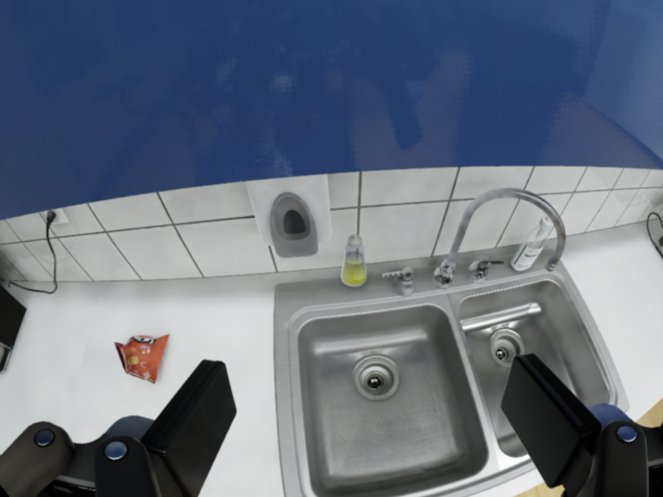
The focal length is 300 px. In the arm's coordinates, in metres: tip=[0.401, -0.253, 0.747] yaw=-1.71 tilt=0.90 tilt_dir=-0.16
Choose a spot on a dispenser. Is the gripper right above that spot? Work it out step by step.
Dispenser: pixel (296, 224)
Going straight down, the gripper lands at: (350, 444)
Offset right in the image: about -0.093 m
Offset up in the image: about 0.301 m
Image right, in the arm's axes = (cos(yaw), sin(yaw)) = (cos(-1.71), sin(-1.71)) = (-0.139, -0.990)
Image up, in the arm's axes = (-sin(yaw), cos(yaw)) = (0.990, -0.139)
Move = offset right * image right + offset up * image up = -0.093 * (-0.139, -0.990) + 0.301 * (0.990, -0.139) = (0.311, 0.050) m
Target = tip + move = (0.401, -0.253) + (0.311, 0.050) = (0.712, -0.203) m
Distance to move = sqrt(0.311^2 + 0.050^2) = 0.315 m
Lined up (within 0.02 m)? 0.315 >= 0.02, so no
